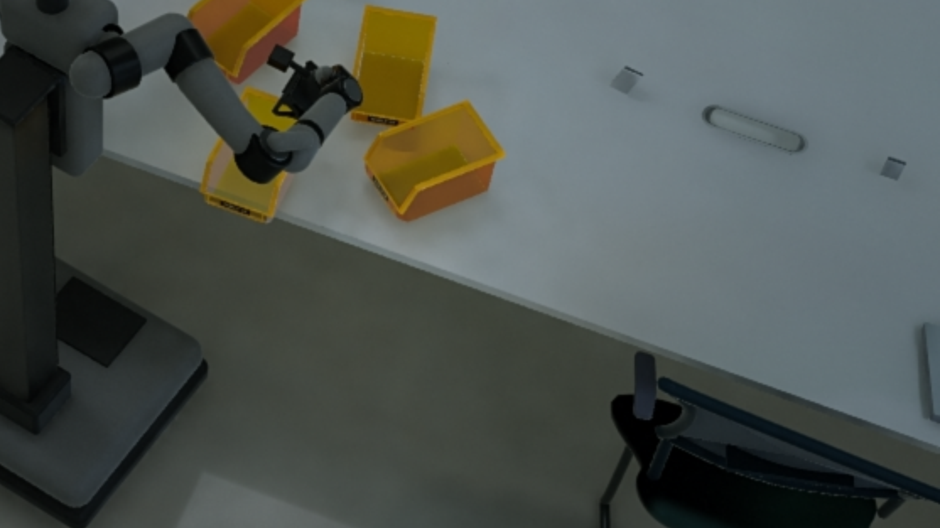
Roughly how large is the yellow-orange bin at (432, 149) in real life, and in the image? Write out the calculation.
Physical span ≈ 25.1 cm
Edges: (374, 185), (494, 137)
Span in pixels = √((494 − 374)² + (185 − 137)²) = 129 px
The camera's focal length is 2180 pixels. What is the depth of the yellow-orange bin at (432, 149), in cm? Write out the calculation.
Depth = focal length × physical span / span in pixels = 2180 × 25.1 / 129 = 424.2 cm
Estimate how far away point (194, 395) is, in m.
4.855
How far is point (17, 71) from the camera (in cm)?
378.5
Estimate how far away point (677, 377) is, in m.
5.022
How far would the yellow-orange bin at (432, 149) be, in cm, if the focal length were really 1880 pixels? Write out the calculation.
Depth = focal length × physical span / span in pixels = 1880 × 25.1 / 129 = 365.8 cm
